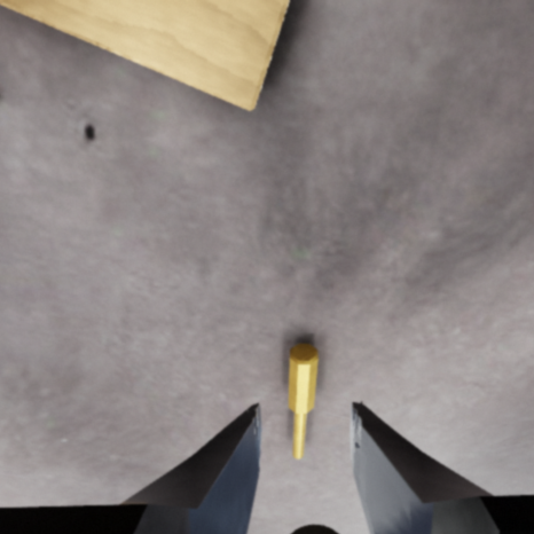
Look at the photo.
> How far is the surface at (119, 455) from my fingertips? Answer in a sentence.
The gap from the gripper tips to the surface at (119, 455) is around 5.4 inches.
> Are the jaws nearer the surface at (53, 205) or the pin? Answer in a sentence.
The hand is nearer to either the surface at (53, 205) or the pin, and that one is the pin.
